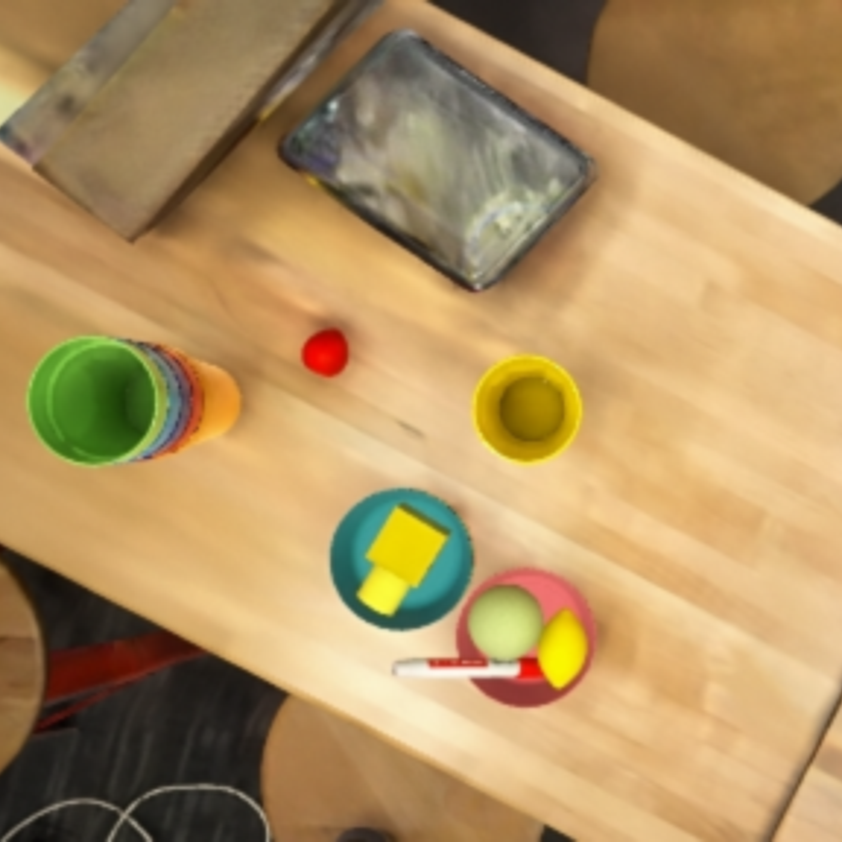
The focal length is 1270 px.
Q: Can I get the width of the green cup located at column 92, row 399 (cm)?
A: 9.7
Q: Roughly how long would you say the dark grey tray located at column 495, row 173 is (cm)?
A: 21.2
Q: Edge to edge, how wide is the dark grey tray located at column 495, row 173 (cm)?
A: 15.0
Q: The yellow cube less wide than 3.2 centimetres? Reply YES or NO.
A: NO
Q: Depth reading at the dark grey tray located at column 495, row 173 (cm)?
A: 107.2
